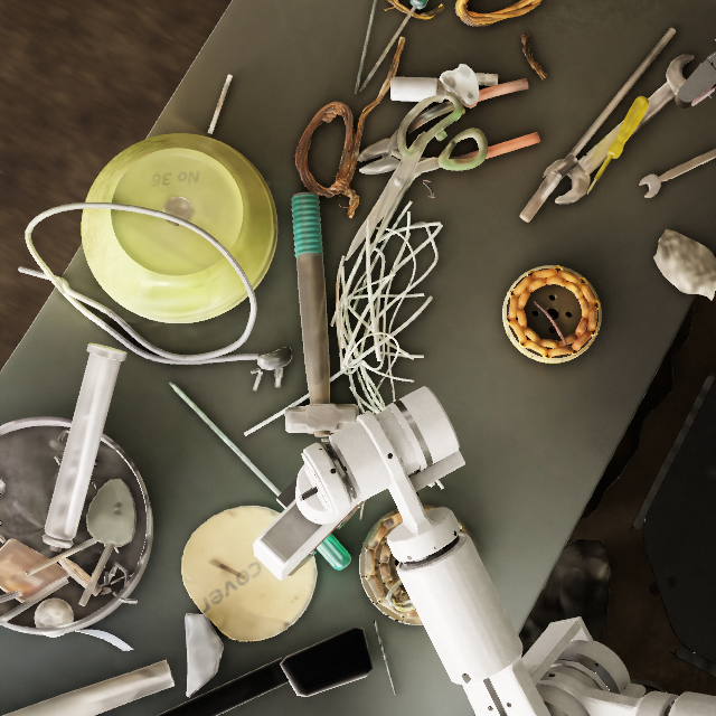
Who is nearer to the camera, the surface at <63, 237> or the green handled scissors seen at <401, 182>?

green handled scissors seen at <401, 182>

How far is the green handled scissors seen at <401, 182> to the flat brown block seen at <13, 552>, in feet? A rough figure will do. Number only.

2

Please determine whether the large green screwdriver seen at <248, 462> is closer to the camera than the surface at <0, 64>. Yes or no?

yes

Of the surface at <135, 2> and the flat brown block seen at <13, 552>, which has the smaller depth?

flat brown block seen at <13, 552>

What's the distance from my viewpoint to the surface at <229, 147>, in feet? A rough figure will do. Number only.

8

